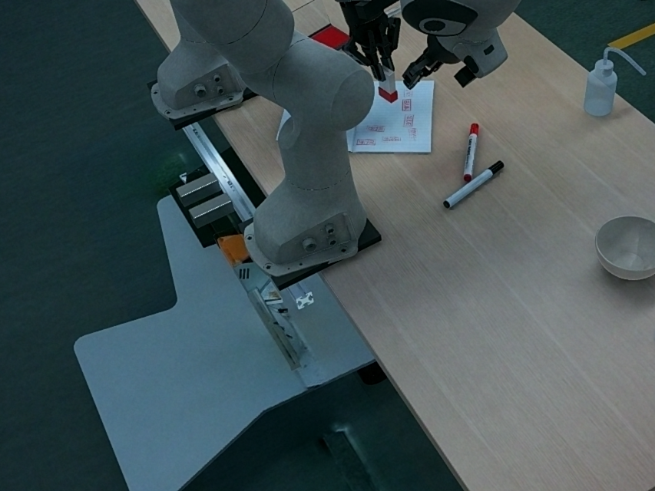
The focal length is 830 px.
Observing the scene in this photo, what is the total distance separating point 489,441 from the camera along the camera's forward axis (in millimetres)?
1189

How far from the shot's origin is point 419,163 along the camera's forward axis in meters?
1.573

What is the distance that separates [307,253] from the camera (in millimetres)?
1431

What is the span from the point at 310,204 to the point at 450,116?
1.418ft

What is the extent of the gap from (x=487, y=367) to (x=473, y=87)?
0.669m

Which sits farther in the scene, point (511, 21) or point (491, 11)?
point (511, 21)

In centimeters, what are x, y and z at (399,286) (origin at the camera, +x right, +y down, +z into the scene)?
(12.1, 6.9, 139.0)

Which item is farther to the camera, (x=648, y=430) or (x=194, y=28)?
(x=648, y=430)

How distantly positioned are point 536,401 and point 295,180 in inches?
20.14

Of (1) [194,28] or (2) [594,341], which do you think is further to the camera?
(2) [594,341]

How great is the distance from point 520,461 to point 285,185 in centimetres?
58.3

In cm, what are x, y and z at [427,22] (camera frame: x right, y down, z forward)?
(14.7, -32.9, 121.7)

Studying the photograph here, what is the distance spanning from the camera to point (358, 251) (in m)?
1.447

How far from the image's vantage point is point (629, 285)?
1331 mm

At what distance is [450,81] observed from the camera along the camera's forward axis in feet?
5.637

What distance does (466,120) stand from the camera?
5.367 ft

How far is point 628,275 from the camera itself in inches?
50.65

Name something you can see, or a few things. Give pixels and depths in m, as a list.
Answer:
- black-capped marker (450, 202): 1.479 m
- white squeeze bottle (598, 103): 1.567 m
- bowl (634, 253): 1.363 m
- small stamp (387, 91): 1.605 m
- red-capped marker (472, 148): 1.558 m
